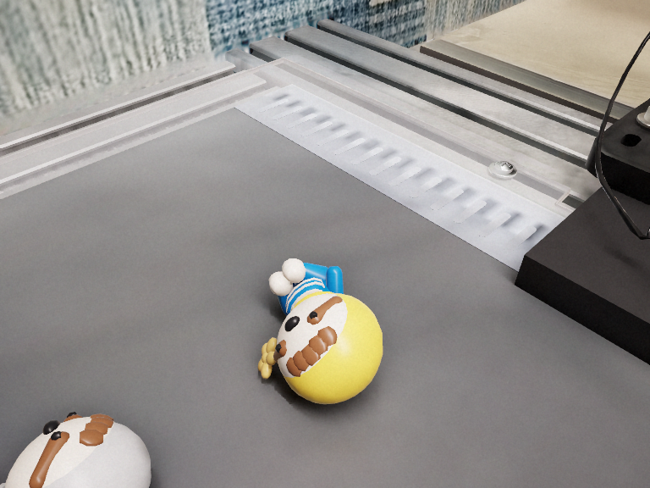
Subtracting the depth of the spot at (136, 473) from that of the spot at (157, 328) gives 0.055 meters.
Subtracting the depth of the spot at (264, 426) from that of the spot at (301, 103) gives 0.137 meters.
Subtracting the depth of the spot at (254, 392) from that of the spot at (476, 296) gives 0.027 meters.
In camera coordinates, the spot at (627, 369) has a depth of 0.155 meters.
The Euclidean distance from the spot at (301, 103) to the spot at (157, 328) measures 0.155 meters.
Between the spot at (264, 426) and the spot at (136, 473), the distance is 0.038 meters.
